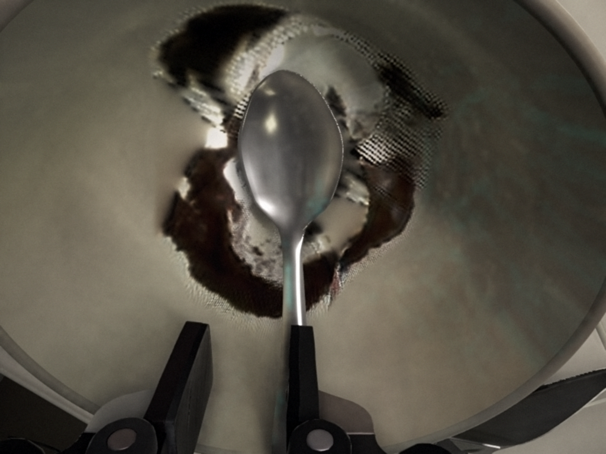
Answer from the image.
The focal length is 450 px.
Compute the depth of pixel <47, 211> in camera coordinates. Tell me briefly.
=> Close to 11.5 cm.
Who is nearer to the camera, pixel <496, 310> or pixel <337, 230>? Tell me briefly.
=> Pixel <496, 310>, it seems.
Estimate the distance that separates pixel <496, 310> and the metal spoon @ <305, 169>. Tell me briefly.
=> Best guess: 6.9 cm.
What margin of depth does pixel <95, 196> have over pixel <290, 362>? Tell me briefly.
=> Pixel <95, 196> sits 2.3 cm further back.
